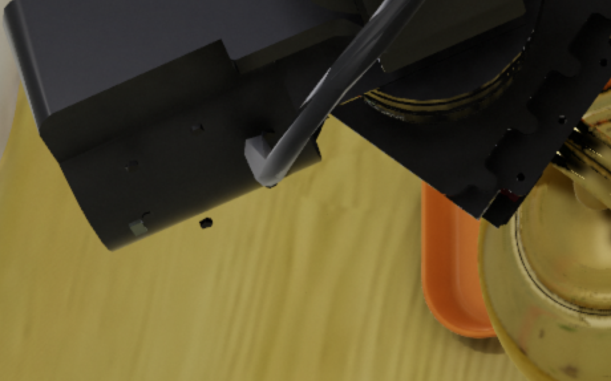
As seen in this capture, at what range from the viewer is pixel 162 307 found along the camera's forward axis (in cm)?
106.7

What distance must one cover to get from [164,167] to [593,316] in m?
0.272

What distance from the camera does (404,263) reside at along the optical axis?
1.011m

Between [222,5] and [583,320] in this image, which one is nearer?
[222,5]

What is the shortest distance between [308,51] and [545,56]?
12.5 cm

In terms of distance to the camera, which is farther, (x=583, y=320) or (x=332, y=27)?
(x=583, y=320)

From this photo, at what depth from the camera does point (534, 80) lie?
0.682 metres

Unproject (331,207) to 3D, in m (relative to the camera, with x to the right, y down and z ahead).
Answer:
(0.011, 0.007, 1.039)

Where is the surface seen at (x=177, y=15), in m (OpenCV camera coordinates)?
(-0.030, -0.041, 0.566)

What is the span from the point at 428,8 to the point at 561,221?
30.8 centimetres

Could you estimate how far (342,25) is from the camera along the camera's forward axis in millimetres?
557

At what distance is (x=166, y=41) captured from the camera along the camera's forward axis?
0.564 metres

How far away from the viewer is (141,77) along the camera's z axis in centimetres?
56.3

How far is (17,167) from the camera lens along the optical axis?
1136 mm

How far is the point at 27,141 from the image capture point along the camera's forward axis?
3.734ft

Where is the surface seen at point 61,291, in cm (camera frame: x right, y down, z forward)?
(-11.1, 4.6, 109.8)

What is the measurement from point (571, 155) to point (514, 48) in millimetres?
175

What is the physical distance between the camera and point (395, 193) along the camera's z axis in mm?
1025

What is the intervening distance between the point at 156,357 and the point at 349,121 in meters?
0.394

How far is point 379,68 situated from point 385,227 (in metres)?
0.446
